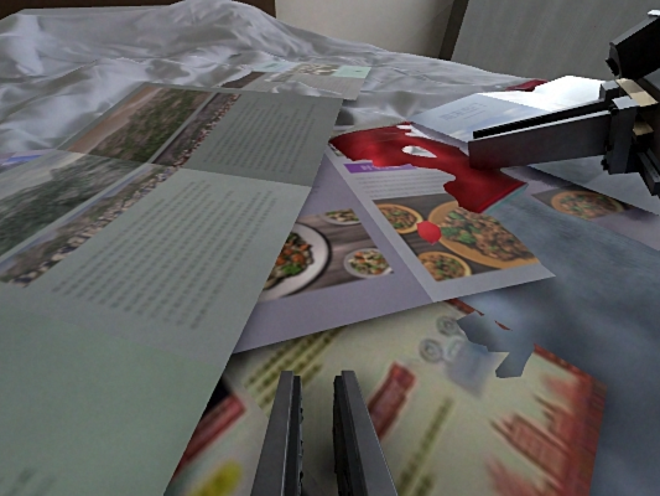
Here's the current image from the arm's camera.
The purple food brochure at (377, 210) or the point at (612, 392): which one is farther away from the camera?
the purple food brochure at (377, 210)

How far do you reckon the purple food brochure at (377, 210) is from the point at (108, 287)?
147 mm

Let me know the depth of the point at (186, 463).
75 mm

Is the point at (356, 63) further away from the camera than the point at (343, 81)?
yes

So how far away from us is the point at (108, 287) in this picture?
107 mm

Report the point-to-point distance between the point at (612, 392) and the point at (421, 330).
68 mm

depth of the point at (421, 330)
116 mm

